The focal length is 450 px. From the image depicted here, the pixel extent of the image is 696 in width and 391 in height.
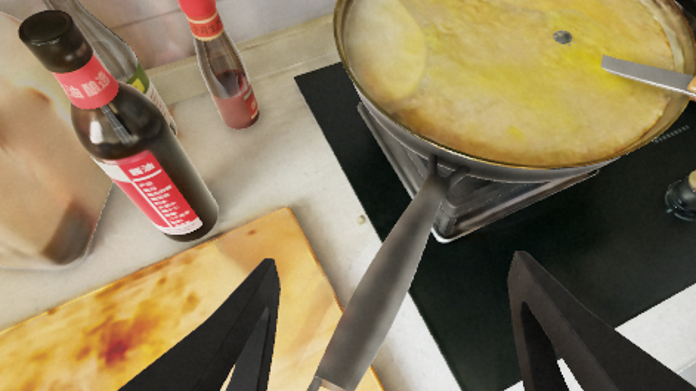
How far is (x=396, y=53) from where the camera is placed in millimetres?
407

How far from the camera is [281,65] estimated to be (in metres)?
0.623

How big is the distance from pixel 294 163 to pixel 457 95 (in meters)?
0.232

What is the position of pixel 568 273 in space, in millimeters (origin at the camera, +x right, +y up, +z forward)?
(229, -81, 447)

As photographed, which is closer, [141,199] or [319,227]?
[141,199]

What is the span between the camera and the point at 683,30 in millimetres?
390

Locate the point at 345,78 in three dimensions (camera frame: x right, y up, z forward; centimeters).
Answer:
(-0.2, 15.2, 60.0)

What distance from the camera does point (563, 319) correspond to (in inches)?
3.74

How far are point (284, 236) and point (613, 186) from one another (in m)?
0.378

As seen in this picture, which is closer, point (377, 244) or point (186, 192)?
point (186, 192)

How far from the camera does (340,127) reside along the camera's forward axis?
0.559 meters

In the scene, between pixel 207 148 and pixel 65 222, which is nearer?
pixel 65 222

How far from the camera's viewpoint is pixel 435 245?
471 mm

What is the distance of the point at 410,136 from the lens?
0.352 meters

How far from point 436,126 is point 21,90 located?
350mm

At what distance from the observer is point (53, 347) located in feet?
1.411

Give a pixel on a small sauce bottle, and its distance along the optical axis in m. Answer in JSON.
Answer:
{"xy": [232, 102], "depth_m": 0.533}

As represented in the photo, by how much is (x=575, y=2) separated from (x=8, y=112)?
516 millimetres

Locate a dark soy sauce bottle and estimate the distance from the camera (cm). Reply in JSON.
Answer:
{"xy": [142, 143], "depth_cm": 36.6}
